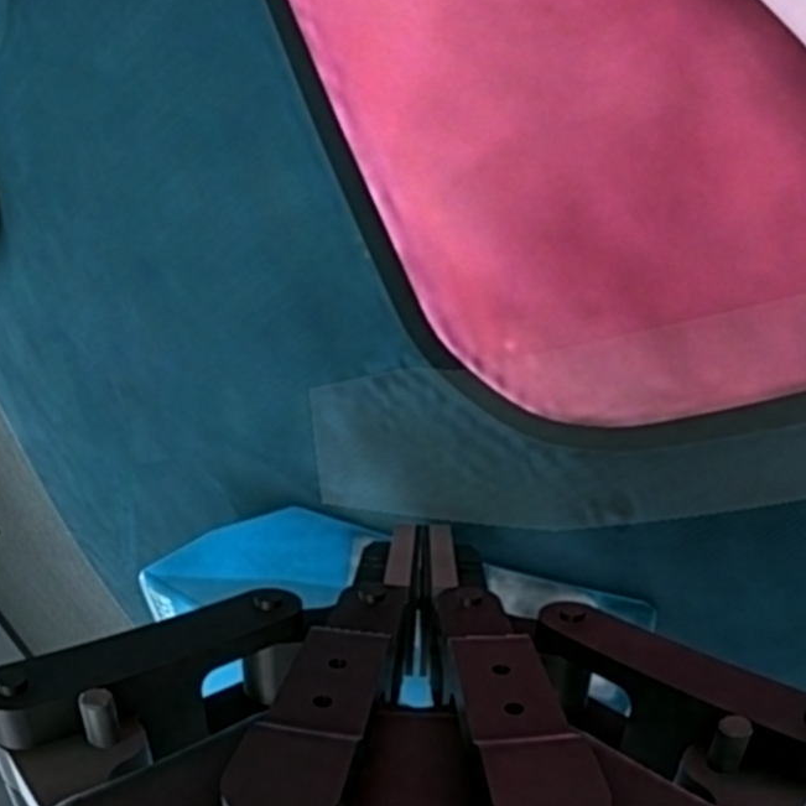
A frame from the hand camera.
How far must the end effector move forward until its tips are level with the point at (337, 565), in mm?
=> 20
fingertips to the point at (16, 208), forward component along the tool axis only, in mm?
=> 67
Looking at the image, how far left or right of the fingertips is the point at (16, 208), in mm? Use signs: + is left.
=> +162
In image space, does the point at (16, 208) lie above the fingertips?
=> yes
